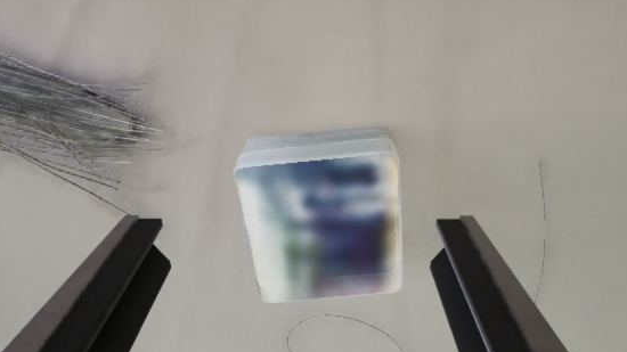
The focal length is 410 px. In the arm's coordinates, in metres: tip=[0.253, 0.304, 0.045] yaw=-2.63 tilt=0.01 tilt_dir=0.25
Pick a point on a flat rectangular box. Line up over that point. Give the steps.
Flat rectangular box: pixel (252, 141)
Going straight down, the gripper lands at: (305, 187)
Error right in the image ≈ -0.025 m
Error up in the image ≈ 0.011 m
Image right, in the arm's axes = (cos(yaw), sin(yaw)) = (cos(-2.63), sin(-2.63)) = (-0.872, -0.490)
Image up, in the arm's axes = (-sin(yaw), cos(yaw)) = (0.490, -0.872)
Move = error right * image right + error up * image up = -0.025 * (-0.872, -0.490) + 0.011 * (0.490, -0.872) = (0.027, 0.003) m
Target = tip + move = (0.253, 0.304) + (0.027, 0.003) = (0.280, 0.307) m
Length of the move = sqrt(0.027^2 + 0.003^2) = 0.027 m
Lined up before the move (within 0.02 m)? 0.027 >= 0.02, so no
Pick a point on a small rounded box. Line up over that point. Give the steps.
Small rounded box: pixel (304, 251)
Going straight down, the gripper lands at: (305, 187)
Error right in the image ≈ -0.001 m
Error up in the image ≈ -0.033 m
Image right, in the arm's axes = (cos(yaw), sin(yaw)) = (cos(-2.63), sin(-2.63)) = (-0.872, -0.490)
Image up, in the arm's axes = (-sin(yaw), cos(yaw)) = (0.490, -0.872)
Move = error right * image right + error up * image up = -0.001 * (-0.872, -0.490) + (-0.033) * (0.490, -0.872) = (-0.015, 0.029) m
Target = tip + move = (0.253, 0.304) + (-0.015, 0.029) = (0.238, 0.333) m
Length of the move = sqrt((-0.015)^2 + 0.029^2) = 0.033 m
Lined up before the move (within 0.02 m)? 0.033 >= 0.02, so no
